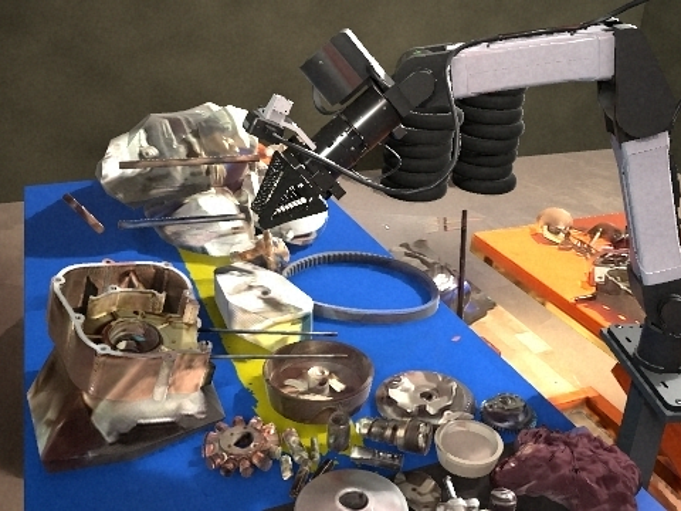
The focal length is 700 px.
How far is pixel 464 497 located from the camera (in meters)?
0.729

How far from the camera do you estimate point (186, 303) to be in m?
0.866

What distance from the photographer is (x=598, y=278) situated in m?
1.684

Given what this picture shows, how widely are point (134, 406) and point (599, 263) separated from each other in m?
1.263

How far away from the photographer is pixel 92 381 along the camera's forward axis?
0.754 m

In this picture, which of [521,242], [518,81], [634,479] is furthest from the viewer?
[521,242]

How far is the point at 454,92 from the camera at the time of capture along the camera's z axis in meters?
0.786

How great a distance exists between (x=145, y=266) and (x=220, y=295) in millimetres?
179

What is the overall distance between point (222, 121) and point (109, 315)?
2.155ft

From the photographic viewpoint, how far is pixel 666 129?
2.569 ft

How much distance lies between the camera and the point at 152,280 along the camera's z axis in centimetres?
90.7

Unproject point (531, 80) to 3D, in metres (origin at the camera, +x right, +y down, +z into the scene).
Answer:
(0.215, -0.198, 0.781)

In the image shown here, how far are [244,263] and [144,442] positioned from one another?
0.398 metres

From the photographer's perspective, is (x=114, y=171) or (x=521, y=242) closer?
(x=114, y=171)

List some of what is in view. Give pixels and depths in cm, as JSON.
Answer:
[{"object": "maroon rag", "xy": [576, 463], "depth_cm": 72.0}, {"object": "toothed drive belt", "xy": [406, 312], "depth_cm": 105.2}]

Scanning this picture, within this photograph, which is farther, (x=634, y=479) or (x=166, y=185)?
(x=166, y=185)

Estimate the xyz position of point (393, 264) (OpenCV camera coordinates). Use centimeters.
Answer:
(9.2, 1.6, 121.0)

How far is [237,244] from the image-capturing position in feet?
4.003
